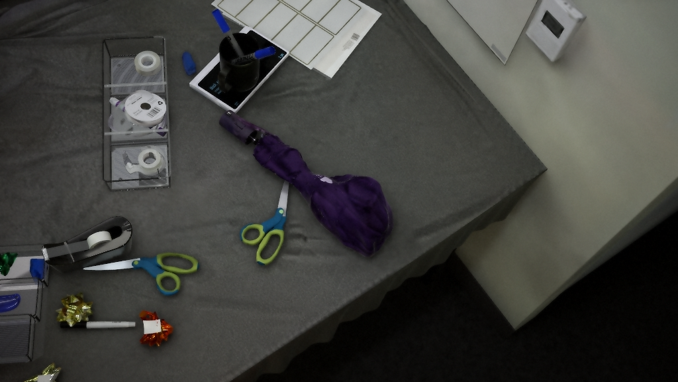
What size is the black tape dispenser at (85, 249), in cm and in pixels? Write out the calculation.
Real size ~ 15.3 cm
Edge pixels: (49, 264), (132, 231)
Apparent size = sqrt((132 - 49)**2 + (264 - 231)**2) = 89 px
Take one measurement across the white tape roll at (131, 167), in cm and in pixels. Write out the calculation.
Real size ~ 8.3 cm
Edge pixels: (124, 166), (164, 157)
Apparent size = sqrt((164 - 124)**2 + (166 - 157)**2) = 41 px
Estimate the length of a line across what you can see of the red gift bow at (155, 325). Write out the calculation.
Real size ~ 5.7 cm
Edge pixels: (155, 311), (156, 344)
Apparent size = sqrt((156 - 155)**2 + (344 - 311)**2) = 33 px
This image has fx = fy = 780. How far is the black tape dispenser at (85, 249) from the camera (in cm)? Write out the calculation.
Distance = focal length * real size / apparent size = 780 * 15.3 / 89 = 134.1 cm
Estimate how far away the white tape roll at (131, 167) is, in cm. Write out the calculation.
Distance = focal length * real size / apparent size = 780 * 8.3 / 41 = 157.9 cm
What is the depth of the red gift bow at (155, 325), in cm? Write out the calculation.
Distance = focal length * real size / apparent size = 780 * 5.7 / 33 = 134.7 cm
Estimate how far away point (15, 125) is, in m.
1.566
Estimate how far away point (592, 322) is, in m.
2.281
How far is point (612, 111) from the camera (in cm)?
140.0
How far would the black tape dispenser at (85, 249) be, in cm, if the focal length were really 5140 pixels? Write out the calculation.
Distance = focal length * real size / apparent size = 5140 * 15.3 / 89 = 883.6 cm
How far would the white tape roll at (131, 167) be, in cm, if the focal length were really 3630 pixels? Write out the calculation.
Distance = focal length * real size / apparent size = 3630 * 8.3 / 41 = 734.9 cm
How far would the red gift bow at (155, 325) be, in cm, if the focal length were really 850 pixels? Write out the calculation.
Distance = focal length * real size / apparent size = 850 * 5.7 / 33 = 146.8 cm
